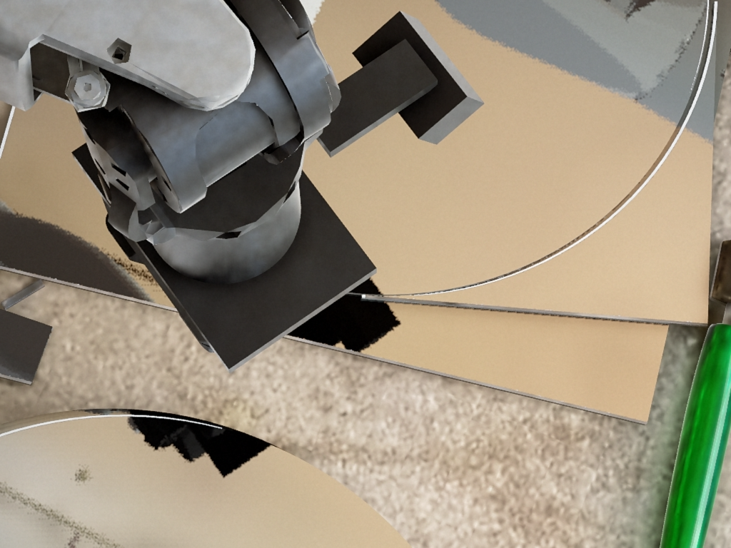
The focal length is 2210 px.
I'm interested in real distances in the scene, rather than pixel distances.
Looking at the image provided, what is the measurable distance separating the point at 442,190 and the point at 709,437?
0.163 metres

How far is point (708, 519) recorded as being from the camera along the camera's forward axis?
0.970 m

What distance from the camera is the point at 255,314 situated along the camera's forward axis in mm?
795

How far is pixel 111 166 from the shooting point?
68.0cm

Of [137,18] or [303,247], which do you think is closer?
[137,18]

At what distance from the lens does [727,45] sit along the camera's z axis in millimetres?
1037

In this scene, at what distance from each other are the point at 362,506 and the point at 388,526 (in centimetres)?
1.4

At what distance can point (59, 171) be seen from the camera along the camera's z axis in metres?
0.999

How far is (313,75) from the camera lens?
671 mm

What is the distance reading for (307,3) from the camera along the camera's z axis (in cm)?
102.4

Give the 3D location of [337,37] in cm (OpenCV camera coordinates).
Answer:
(-1.3, -10.9, 102.1)

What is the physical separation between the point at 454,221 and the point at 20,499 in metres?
0.239

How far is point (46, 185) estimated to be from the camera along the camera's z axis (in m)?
0.997

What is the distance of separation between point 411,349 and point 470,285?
4.0cm

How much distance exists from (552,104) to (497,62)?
32 millimetres

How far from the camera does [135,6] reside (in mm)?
646

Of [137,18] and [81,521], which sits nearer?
[137,18]

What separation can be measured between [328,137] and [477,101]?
0.198 feet

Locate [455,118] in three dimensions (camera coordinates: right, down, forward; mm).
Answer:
(33, -58, 818)

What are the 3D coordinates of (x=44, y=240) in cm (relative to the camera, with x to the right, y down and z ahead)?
(-14.4, -1.5, 99.1)

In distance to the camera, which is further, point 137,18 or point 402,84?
point 402,84

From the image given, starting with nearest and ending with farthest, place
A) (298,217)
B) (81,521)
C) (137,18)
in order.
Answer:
1. (137,18)
2. (298,217)
3. (81,521)

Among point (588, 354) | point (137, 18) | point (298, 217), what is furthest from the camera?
point (588, 354)
